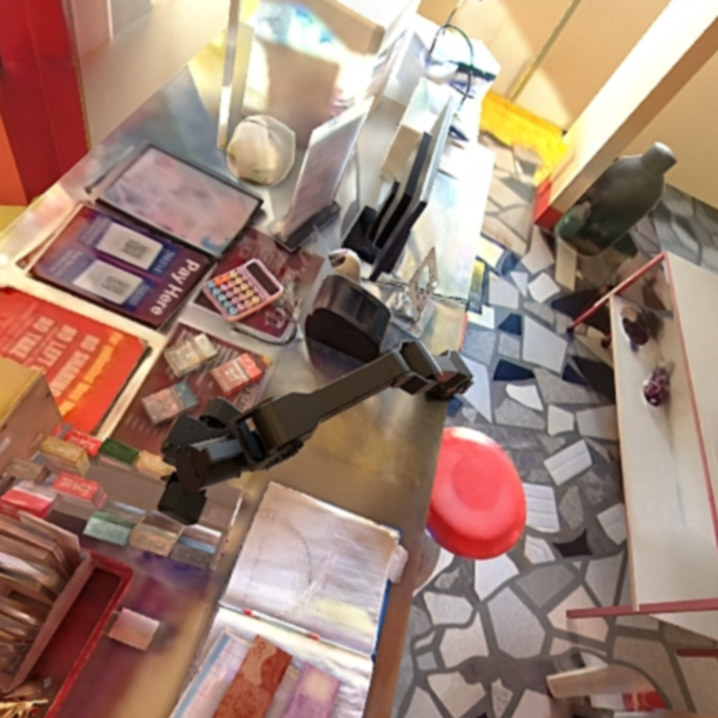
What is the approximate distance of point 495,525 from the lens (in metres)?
1.34

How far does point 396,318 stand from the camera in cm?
121.2

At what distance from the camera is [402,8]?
1.16 meters

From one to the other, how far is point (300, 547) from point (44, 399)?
1.555 feet

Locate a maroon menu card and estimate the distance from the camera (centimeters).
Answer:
[260, 245], 118.5 centimeters

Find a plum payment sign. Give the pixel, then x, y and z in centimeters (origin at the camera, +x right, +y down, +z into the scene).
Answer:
[107, 271], at (-52.1, -18.4, 102.1)

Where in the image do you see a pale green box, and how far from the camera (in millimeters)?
(113, 525), 679 millimeters

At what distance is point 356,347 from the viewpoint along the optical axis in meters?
1.09

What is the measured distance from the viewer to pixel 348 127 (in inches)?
41.62

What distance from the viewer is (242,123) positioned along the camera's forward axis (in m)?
1.24

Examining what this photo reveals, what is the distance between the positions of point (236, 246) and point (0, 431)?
0.66 metres

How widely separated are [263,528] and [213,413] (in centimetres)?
24.7

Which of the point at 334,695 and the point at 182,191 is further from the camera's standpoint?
the point at 182,191

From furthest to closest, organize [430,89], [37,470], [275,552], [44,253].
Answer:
[430,89], [44,253], [275,552], [37,470]

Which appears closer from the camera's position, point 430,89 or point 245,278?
point 245,278

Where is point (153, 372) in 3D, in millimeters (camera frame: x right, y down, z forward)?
(-395, 22, 961)

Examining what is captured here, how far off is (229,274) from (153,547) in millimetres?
602

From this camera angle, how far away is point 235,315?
3.461 feet

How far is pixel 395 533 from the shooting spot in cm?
95.2

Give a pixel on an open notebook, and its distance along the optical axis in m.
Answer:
[351,540], 0.925 m

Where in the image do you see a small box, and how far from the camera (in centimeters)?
(173,398), 92.6 centimeters

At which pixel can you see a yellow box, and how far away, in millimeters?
(50, 450), 736 millimeters

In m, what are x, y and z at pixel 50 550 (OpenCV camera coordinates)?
(-0.368, 0.226, 0.614)
